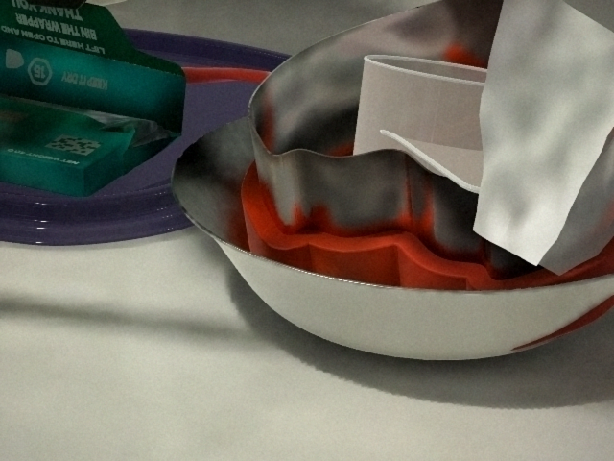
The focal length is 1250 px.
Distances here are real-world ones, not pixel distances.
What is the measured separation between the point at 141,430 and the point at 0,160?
135 millimetres

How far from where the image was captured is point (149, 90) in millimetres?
408

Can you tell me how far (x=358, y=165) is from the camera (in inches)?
11.26

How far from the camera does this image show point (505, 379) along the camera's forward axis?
28.4 centimetres

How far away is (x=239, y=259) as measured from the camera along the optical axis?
28.6cm

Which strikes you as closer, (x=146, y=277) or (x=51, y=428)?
(x=51, y=428)

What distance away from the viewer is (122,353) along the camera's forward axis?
0.291 m

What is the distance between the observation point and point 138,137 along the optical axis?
1.260 feet

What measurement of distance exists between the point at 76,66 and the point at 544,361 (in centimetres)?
20.0

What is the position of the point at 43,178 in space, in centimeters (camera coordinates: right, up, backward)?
(-7.6, 1.5, -36.4)

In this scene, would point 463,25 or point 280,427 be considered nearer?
point 280,427

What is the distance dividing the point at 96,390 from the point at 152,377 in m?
0.013

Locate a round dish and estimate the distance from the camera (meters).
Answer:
(391, 314), 0.270 meters

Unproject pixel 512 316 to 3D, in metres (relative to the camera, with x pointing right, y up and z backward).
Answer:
(0.044, -0.019, -0.271)

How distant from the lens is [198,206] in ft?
1.013

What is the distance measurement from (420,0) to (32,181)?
11.77 inches

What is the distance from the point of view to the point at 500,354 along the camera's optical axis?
288 mm

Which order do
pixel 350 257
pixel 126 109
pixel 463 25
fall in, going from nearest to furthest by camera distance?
1. pixel 350 257
2. pixel 463 25
3. pixel 126 109
